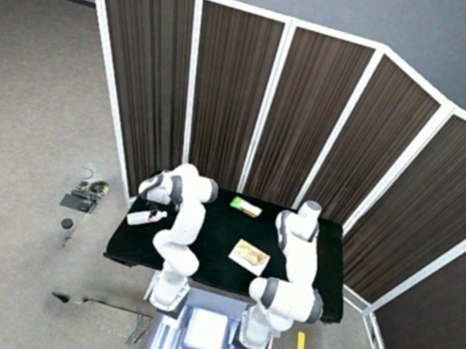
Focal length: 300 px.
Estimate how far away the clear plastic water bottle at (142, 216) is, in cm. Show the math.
Real size: about 21.4 cm
Opposite edges: (127, 219), (164, 214)
Size in pixels = sqrt((164 - 127)^2 + (219 - 214)^2) = 37 px
Distance from the camera = focal length * real size / size in pixels = 300 * 21.4 / 37 = 173.5 cm
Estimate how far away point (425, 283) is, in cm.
194.0
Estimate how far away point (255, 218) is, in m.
2.05
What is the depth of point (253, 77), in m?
1.96
